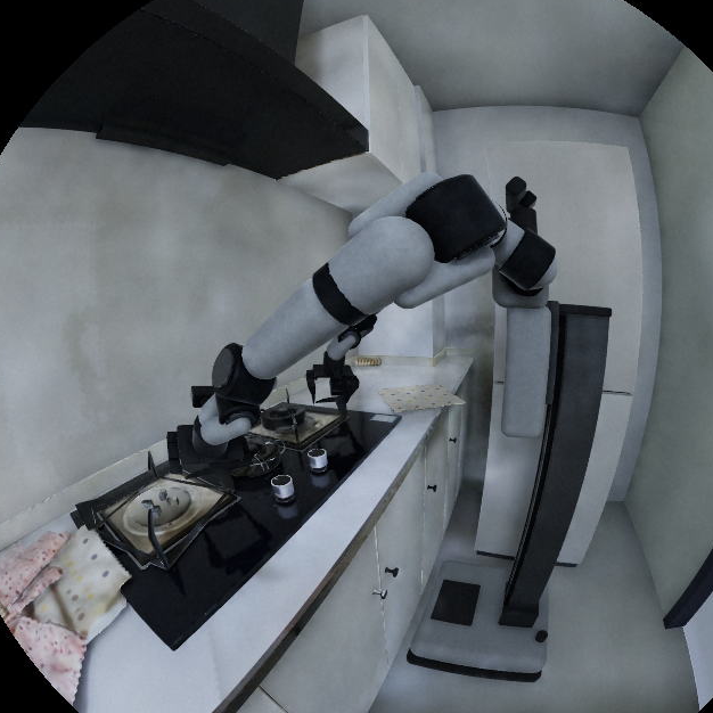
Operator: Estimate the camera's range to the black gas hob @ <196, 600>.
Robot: Looking through the camera, the black gas hob @ <196, 600> is about 10.3 inches away.
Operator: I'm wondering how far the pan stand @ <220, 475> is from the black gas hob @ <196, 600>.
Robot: The actual distance between the black gas hob @ <196, 600> and the pan stand @ <220, 475> is close to 9.9 inches.
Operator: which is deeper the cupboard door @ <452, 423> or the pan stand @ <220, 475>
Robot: In this photo, of the cupboard door @ <452, 423> and the pan stand @ <220, 475>, the more distant one is the cupboard door.
